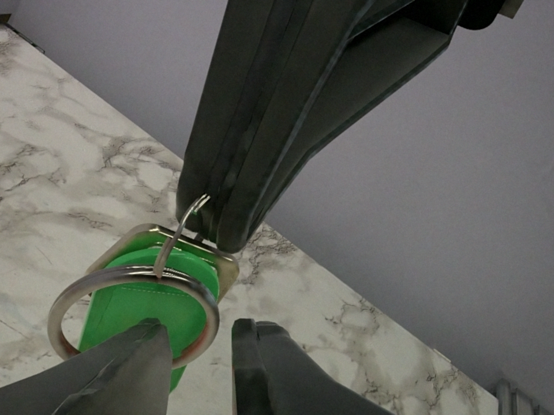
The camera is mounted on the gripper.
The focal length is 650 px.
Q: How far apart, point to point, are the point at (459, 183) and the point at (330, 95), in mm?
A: 604 mm
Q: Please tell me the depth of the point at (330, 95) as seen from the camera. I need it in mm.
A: 132 mm
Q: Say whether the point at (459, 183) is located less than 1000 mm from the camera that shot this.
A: yes
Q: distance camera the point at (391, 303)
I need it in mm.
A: 769 mm
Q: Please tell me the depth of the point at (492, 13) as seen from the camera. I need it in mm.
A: 149 mm
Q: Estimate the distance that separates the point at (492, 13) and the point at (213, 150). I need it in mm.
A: 83 mm
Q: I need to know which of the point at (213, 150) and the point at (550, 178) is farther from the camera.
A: the point at (550, 178)
